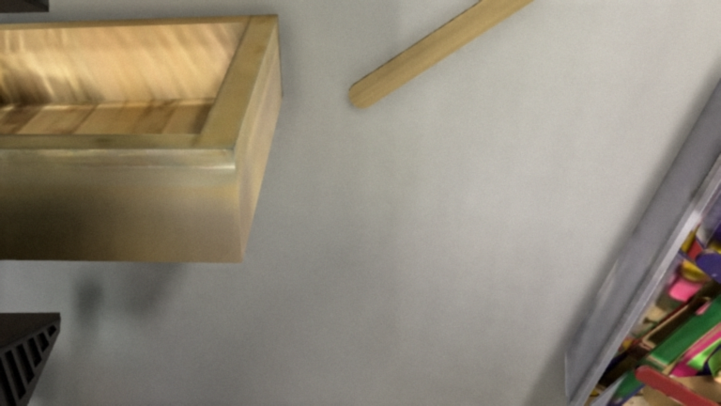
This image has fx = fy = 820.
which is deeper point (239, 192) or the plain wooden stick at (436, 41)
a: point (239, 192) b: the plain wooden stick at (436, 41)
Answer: b
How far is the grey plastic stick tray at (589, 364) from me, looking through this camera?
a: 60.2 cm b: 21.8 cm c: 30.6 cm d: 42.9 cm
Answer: c
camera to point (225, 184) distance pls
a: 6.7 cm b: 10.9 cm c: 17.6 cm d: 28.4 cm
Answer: c
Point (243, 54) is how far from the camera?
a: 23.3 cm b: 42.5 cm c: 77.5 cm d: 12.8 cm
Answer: a
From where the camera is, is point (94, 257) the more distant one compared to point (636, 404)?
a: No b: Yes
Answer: a
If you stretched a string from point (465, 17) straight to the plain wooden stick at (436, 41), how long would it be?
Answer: 1.2 cm
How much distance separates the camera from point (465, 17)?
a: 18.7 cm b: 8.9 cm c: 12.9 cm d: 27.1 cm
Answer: d
